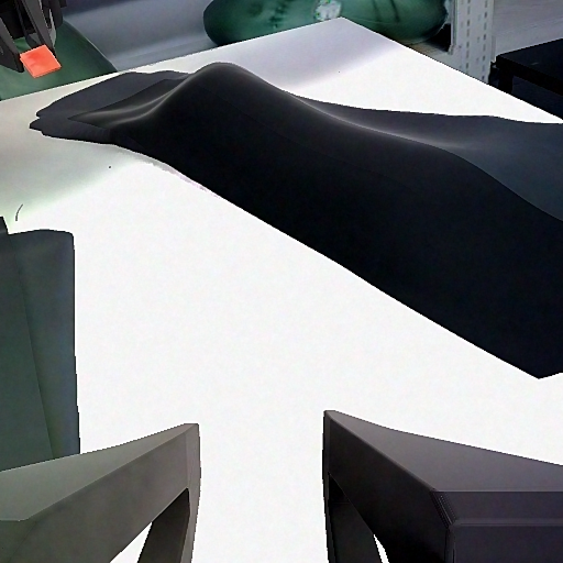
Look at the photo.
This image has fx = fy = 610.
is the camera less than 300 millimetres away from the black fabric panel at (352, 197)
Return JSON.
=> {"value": false}
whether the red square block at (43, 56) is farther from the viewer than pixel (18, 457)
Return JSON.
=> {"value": true}
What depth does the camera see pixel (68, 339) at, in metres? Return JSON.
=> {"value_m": 0.343}
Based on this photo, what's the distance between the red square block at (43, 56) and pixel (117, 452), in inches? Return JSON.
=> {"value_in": 12.7}
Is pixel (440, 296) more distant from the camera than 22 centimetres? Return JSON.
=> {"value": true}
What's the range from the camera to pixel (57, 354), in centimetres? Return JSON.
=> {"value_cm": 32.9}
